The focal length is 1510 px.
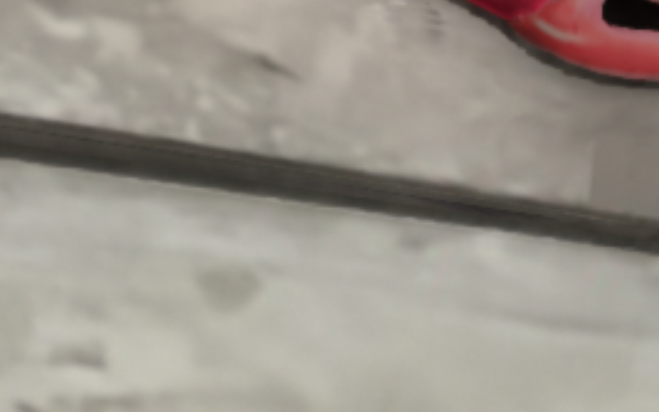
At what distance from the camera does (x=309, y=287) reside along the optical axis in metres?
0.39

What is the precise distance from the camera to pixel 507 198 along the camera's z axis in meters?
0.40

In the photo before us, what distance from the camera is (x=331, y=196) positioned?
15.73 inches

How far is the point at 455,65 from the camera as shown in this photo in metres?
0.40

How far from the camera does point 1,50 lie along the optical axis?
1.234 feet

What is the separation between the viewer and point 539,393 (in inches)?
15.55

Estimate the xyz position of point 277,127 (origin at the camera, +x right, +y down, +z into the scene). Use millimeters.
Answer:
(-13, -20, 385)

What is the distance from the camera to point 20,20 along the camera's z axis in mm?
379

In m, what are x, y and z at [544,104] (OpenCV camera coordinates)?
(0.057, -0.027, 0.401)

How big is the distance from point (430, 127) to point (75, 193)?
93 millimetres

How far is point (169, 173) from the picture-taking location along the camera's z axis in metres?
0.39

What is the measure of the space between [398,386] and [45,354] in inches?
3.53

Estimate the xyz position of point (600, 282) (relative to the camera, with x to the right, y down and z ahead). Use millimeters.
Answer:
(73, 20, 406)

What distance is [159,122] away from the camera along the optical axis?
380 millimetres
